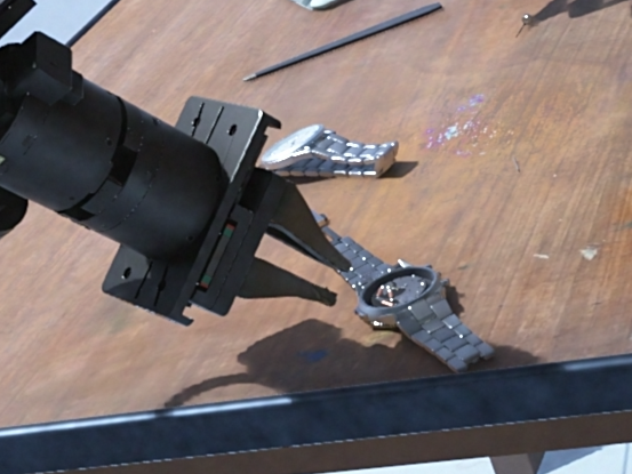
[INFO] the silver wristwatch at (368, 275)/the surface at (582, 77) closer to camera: the silver wristwatch at (368, 275)
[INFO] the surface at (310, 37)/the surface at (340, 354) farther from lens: the surface at (310, 37)
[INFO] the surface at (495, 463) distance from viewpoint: 213.7 centimetres
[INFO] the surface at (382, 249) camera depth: 98.4 centimetres
